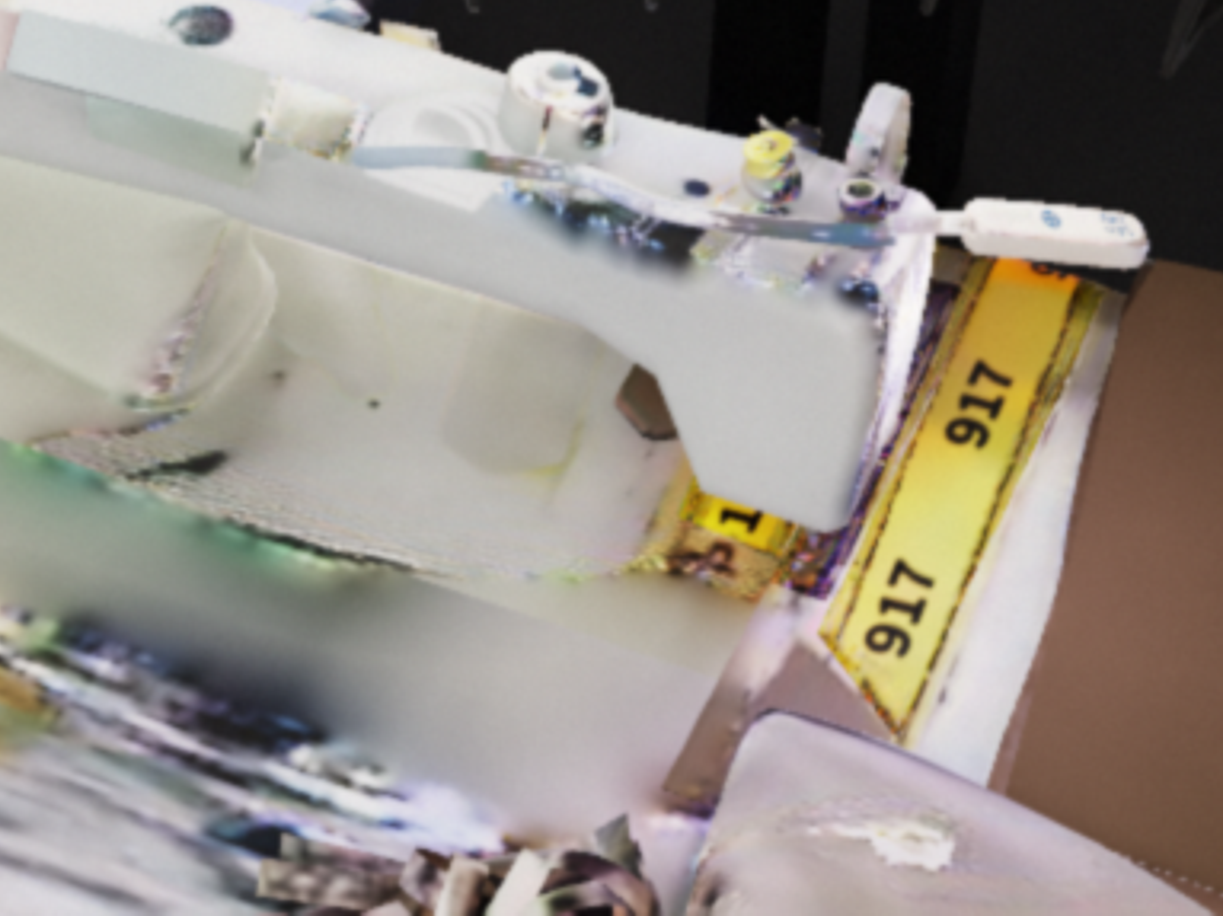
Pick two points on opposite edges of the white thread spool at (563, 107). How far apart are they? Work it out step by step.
True span ≈ 4.7 cm
Endpoints: (501, 98), (616, 115)
Span in the image = √((616 − 501)² + (115 − 98)²) = 116 px
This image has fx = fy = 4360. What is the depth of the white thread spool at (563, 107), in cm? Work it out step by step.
Distance from the camera = focal length × true span / span in the image = 4360 × 4.7 / 116 = 176.7 cm
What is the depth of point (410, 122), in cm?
180.8
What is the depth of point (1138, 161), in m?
2.749
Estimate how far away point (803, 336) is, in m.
1.746
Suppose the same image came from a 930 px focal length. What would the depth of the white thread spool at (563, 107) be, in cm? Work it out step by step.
Distance from the camera = focal length × true span / span in the image = 930 × 4.7 / 116 = 37.7 cm
